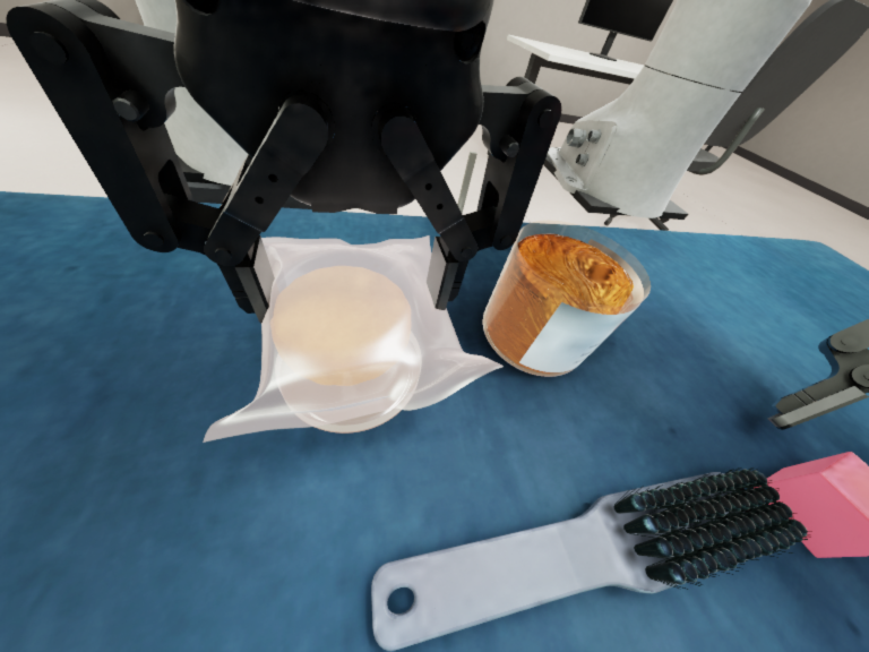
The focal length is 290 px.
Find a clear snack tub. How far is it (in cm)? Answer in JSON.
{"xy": [540, 279], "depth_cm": 15.2}
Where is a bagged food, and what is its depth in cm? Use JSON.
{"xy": [323, 319], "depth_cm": 13.2}
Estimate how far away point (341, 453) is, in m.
0.15
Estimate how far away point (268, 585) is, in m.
0.12
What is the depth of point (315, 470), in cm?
14.4
